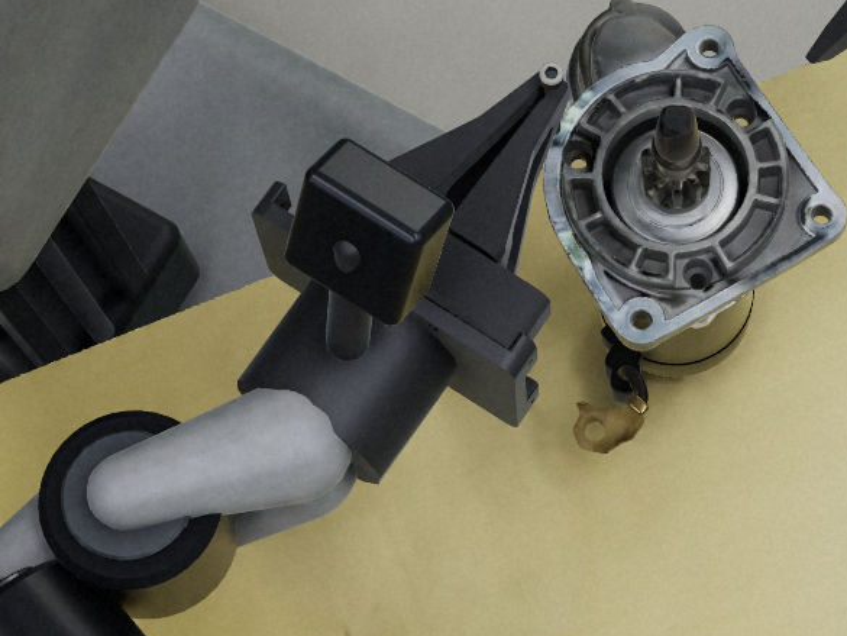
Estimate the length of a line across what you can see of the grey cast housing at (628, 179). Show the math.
Physical size ≈ 9.1 cm
Endpoints: (552, 227), (764, 94)
Size in pixels = sqrt((764 - 552)^2 + (227 - 94)^2) = 250 px
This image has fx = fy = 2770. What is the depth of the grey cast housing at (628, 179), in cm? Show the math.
Distance = focal length * physical size / size in pixels = 2770 * 9.1 / 250 = 100.8 cm
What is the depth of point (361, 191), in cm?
80.8
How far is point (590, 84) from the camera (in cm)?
102.7
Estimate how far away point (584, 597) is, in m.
1.119
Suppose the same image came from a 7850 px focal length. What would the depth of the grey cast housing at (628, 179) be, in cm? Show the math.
Distance = focal length * physical size / size in pixels = 7850 * 9.1 / 250 = 285.7 cm
